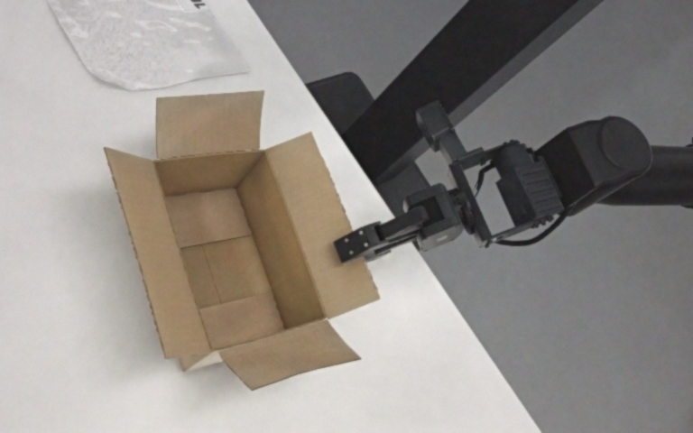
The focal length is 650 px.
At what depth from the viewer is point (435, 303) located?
942 millimetres

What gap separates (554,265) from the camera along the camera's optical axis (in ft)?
7.807

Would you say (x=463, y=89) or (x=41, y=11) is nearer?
(x=41, y=11)

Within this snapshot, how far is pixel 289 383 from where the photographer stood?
0.775 metres

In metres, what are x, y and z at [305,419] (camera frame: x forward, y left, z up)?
(0.766, 0.049, -0.240)

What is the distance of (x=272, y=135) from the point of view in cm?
92.3

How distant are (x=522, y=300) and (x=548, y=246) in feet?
0.997

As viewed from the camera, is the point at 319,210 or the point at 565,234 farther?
the point at 565,234

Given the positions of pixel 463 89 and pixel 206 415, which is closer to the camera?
pixel 206 415

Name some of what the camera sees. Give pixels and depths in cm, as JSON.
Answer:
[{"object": "brown cardboard box", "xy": [233, 261], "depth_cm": 80.3}]

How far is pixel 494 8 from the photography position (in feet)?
4.094

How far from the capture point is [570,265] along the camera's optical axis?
95.57 inches

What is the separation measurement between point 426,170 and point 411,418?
1.486 metres

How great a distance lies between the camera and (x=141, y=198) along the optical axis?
0.645 m

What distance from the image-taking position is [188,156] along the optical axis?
71.6cm

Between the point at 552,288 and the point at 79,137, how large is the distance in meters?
1.906

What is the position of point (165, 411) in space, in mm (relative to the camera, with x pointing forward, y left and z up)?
(691, 193, -209)

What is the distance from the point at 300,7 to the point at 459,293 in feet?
3.726
